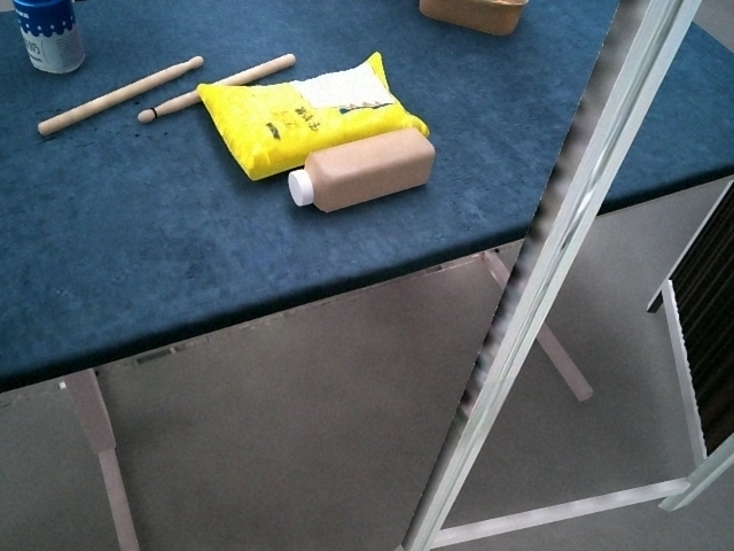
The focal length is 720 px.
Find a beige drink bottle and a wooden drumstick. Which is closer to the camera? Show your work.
Beige drink bottle: at (360, 163), depth: about 79.2 cm
Wooden drumstick: at (247, 76), depth: about 94.2 cm
Comparison: 79.2 < 94.2
Answer: beige drink bottle
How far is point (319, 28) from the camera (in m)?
1.054
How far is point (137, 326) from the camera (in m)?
0.690
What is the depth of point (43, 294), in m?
0.705
